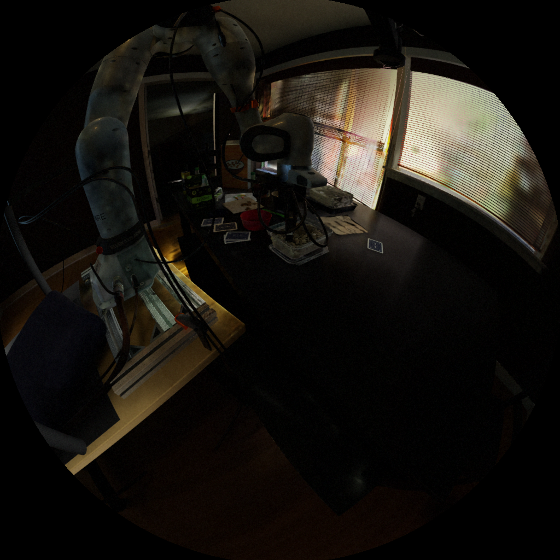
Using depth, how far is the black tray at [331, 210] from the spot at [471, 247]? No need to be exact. 115 cm
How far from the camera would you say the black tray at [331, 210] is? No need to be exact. 86 cm
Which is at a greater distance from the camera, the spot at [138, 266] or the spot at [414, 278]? the spot at [414, 278]
